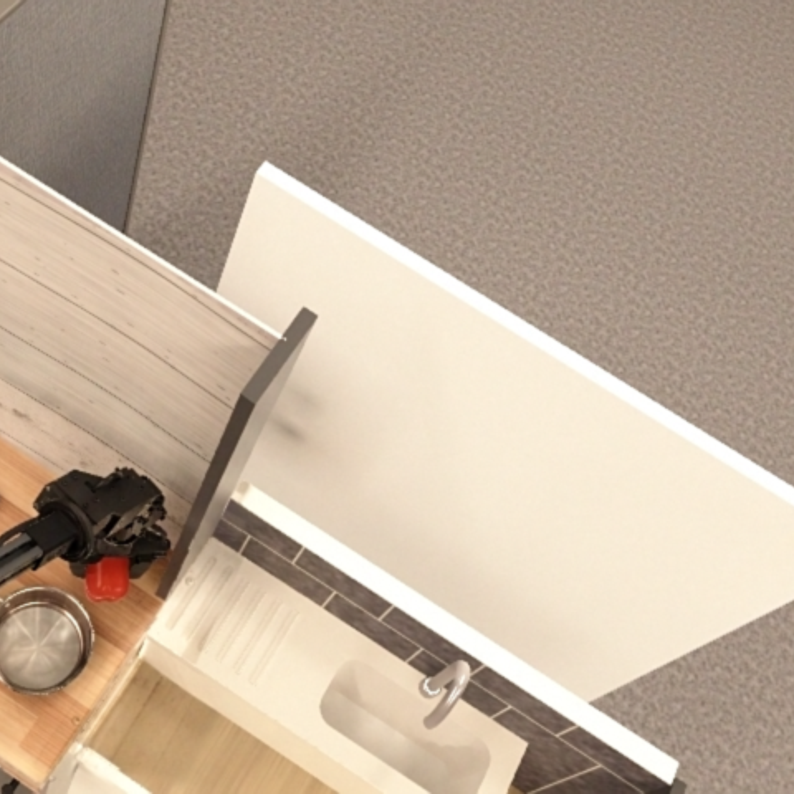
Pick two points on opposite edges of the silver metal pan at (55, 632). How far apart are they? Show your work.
True size ≈ 10.1 cm
Opposite edges: (23, 587), (54, 693)
Size in pixels = sqrt((54 - 23)^2 + (693 - 587)^2) = 110 px
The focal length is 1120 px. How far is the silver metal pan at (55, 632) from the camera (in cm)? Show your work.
Depth = focal length * true size / size in pixels = 1120 * 10.1 / 110 = 102.8 cm
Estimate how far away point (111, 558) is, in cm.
102.2
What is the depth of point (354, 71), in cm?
232.9
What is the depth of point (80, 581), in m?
1.075
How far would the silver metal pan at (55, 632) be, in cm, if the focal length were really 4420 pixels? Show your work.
Depth = focal length * true size / size in pixels = 4420 * 10.1 / 110 = 405.8 cm
